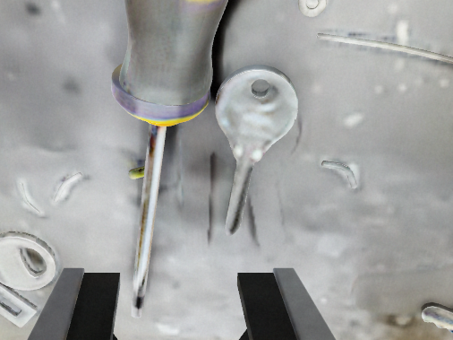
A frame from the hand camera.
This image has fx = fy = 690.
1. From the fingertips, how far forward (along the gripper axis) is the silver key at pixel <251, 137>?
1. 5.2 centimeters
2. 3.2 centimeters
1.
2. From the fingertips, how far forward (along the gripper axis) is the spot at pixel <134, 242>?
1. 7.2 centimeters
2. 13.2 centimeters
1.
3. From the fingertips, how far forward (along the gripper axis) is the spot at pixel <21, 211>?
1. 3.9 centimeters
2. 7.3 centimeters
2.
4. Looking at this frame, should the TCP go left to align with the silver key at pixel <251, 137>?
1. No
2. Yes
1.
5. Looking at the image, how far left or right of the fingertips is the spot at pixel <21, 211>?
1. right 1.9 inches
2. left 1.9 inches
2.
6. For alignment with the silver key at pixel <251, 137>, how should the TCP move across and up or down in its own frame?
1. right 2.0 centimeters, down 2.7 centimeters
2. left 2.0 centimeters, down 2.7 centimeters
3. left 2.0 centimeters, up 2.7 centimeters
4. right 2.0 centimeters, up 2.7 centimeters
4.
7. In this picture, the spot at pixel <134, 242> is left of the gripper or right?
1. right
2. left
2.
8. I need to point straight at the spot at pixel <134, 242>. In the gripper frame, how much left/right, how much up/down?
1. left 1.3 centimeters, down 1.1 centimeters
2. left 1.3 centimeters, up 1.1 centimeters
1.
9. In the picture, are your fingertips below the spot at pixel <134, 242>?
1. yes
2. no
1.
